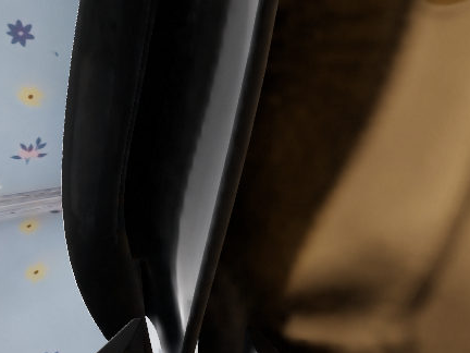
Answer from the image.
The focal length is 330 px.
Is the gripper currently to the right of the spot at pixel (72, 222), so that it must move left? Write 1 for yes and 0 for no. 1
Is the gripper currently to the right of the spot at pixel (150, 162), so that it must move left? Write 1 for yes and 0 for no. 1
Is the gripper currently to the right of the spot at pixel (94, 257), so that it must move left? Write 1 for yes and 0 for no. 1
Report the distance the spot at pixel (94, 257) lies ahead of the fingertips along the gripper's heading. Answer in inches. 0.5 inches
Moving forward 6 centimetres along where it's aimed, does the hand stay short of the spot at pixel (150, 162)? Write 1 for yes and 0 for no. 1
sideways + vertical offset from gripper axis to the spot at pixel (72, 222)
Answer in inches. 1.5 inches left / 1.4 inches up
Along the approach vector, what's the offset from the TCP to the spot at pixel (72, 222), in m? 0.010 metres
